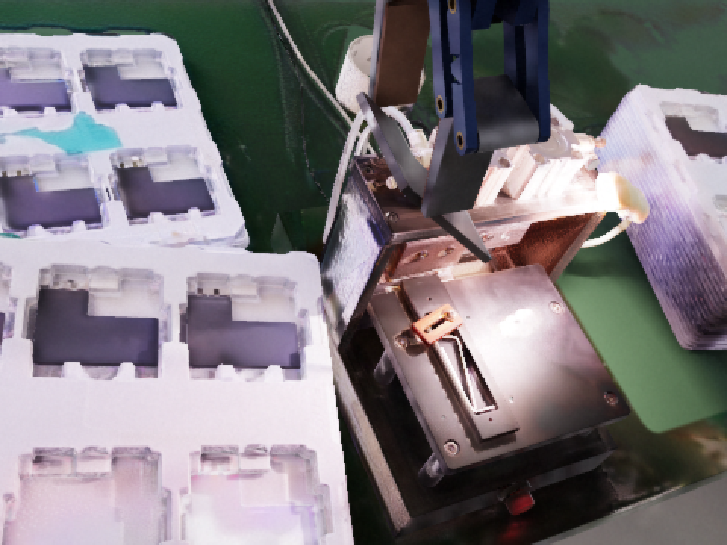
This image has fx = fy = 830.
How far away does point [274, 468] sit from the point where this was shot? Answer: 550 mm
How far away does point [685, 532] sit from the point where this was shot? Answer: 1621 mm
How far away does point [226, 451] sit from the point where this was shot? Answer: 546 mm
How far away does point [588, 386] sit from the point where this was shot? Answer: 647 mm
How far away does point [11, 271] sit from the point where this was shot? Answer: 580 mm
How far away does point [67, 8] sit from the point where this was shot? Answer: 896 mm
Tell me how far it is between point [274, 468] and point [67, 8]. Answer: 595 mm
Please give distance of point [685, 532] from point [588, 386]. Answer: 1157 mm
